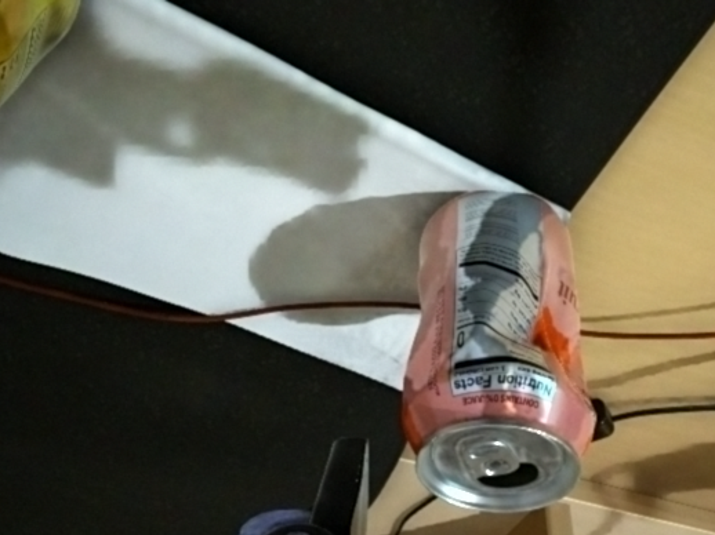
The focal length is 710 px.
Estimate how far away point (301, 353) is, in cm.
37.6
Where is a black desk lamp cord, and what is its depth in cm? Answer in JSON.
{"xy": [642, 412], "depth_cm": 39.8}
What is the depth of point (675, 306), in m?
0.354
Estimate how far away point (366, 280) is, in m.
0.339
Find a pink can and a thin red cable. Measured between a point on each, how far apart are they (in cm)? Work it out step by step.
Pink can: at (518, 425), depth ≈ 21.2 cm
Thin red cable: at (178, 319), depth ≈ 34.5 cm
Offset in the image plane ≈ 15.2 cm
Depth offset = 34.5 − 21.2 = 13.3 cm
Distance = √(offset in the image plane² + depth offset²) = √(15.2² + 13.3²) = 20.2 cm
